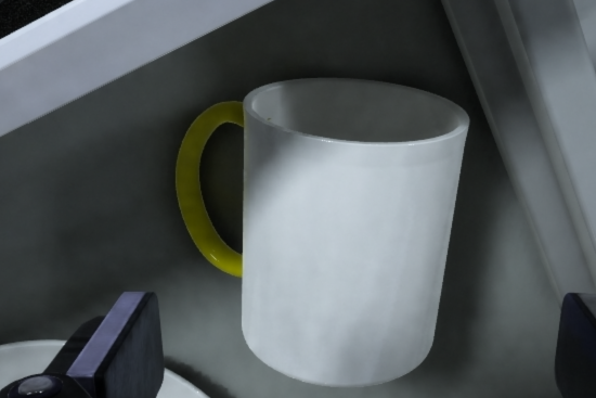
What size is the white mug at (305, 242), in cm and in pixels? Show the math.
Actual span ≈ 12.1 cm
Opposite edges: (284, 374), (333, 78)
Apparent span = √((333 - 284)² + (374 - 78)²) = 300 px
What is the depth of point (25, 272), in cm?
34.3
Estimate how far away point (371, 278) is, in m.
0.250
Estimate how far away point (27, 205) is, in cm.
32.7
